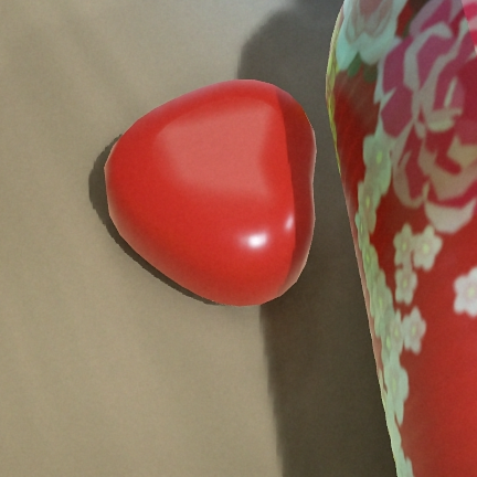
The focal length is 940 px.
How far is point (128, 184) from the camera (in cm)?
19.6
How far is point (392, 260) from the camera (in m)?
0.151
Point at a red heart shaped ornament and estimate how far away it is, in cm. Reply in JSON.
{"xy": [186, 203], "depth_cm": 19.2}
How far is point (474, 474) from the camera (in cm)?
12.6
